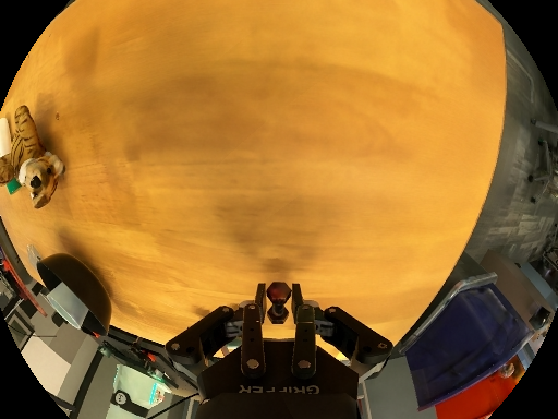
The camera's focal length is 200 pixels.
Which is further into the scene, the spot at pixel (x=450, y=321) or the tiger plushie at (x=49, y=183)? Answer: spot at pixel (x=450, y=321)
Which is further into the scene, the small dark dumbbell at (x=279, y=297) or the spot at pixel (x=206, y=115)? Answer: small dark dumbbell at (x=279, y=297)
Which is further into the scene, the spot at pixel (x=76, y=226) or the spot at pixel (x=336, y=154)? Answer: spot at pixel (x=76, y=226)
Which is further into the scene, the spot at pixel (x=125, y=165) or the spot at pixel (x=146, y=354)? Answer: spot at pixel (x=146, y=354)
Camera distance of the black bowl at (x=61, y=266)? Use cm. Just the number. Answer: 16.0
